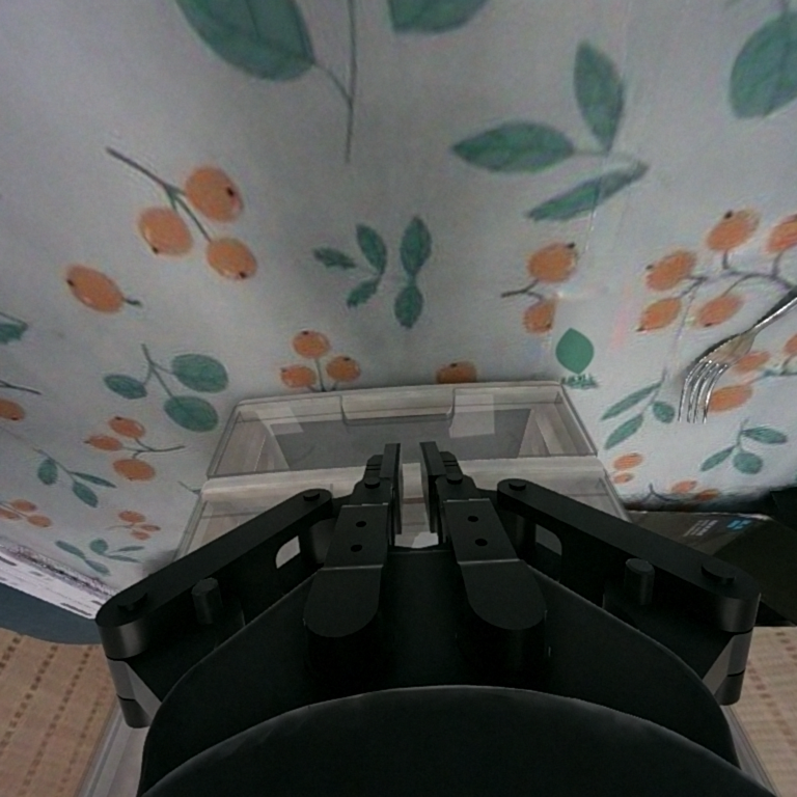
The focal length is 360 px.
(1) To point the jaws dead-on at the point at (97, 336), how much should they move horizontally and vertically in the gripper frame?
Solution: 6.8 inches to the left, then 2.1 inches up
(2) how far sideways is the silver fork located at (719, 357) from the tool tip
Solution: 7.4 inches to the right
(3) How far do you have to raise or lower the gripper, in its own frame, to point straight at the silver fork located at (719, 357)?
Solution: 1.5 inches up
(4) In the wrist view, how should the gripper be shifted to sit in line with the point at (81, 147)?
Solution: 5.1 inches to the left, then 5.0 inches up
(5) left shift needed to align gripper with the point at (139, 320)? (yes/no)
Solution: yes
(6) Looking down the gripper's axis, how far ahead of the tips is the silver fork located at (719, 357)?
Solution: 3.0 inches
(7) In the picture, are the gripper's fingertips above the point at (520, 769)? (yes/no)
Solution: yes
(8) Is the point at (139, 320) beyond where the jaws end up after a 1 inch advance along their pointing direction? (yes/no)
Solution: yes
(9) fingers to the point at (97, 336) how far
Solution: 7.4 inches
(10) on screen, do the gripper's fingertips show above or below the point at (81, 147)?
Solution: below
